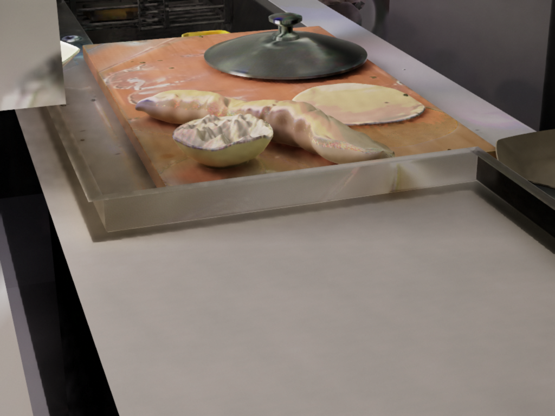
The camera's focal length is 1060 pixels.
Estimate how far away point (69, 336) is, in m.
1.749
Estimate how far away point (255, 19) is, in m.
2.108
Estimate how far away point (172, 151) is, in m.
1.257
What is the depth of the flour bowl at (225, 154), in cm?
119.4
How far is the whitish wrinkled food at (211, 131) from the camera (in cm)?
121.1
